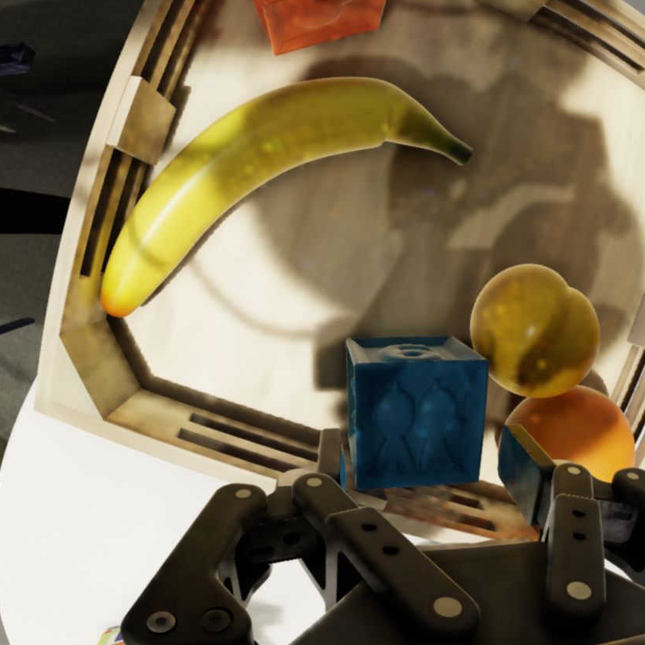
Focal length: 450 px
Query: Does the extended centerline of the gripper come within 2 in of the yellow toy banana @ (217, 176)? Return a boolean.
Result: False
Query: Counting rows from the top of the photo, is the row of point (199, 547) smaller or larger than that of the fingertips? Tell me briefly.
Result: The row number is larger for point (199, 547).
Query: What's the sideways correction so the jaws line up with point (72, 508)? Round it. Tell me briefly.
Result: 8 in to the left or so.
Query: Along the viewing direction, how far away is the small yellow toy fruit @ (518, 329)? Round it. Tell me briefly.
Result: 6 in or so.
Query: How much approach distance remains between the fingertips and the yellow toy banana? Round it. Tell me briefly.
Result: Roughly 1 in.
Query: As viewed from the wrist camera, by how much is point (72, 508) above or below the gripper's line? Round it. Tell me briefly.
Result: I'd say 3 in down.
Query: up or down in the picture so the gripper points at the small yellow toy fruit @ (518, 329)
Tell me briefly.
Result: Up in the wrist-cam view.
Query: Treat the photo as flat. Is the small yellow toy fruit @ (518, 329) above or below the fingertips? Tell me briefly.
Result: In the photo, the small yellow toy fruit @ (518, 329) is above the fingertips.
